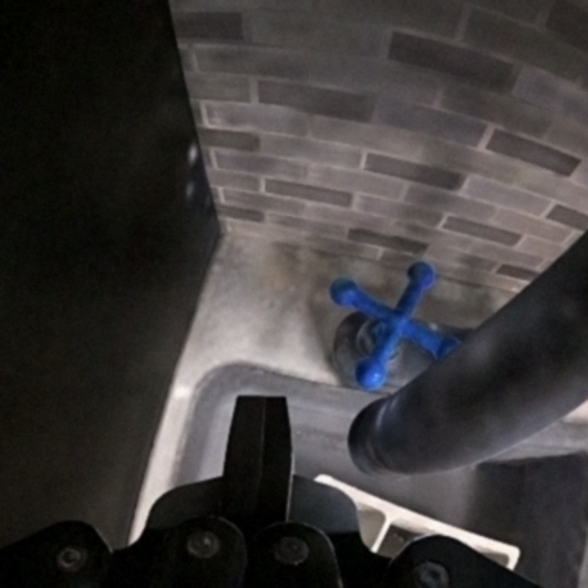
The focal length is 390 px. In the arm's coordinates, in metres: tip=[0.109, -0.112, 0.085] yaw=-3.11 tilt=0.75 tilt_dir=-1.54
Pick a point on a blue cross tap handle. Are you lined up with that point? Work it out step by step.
Blue cross tap handle: pixel (392, 320)
Going straight down, the gripper lands at: (278, 449)
Error right in the picture ≈ 0.046 m
Error up in the picture ≈ 0.045 m
Picture right, in the arm's axes = (cos(yaw), sin(yaw)) = (cos(-3.11), sin(-3.11)) = (-1.000, -0.032)
Picture up, in the arm's axes = (-sin(yaw), cos(yaw)) = (0.032, -1.000)
Move = error right × picture right + error up × picture up = 0.046 × (-1.000, -0.032) + 0.045 × (0.032, -1.000) = (-0.045, -0.046) m
Target = tip + move = (0.109, -0.112) + (-0.045, -0.046) = (0.064, -0.158) m
Length of the move = √((-0.045)² + (-0.046)²) = 0.064 m
Lined up (within 0.02 m)? 0.064 ≥ 0.02, so no
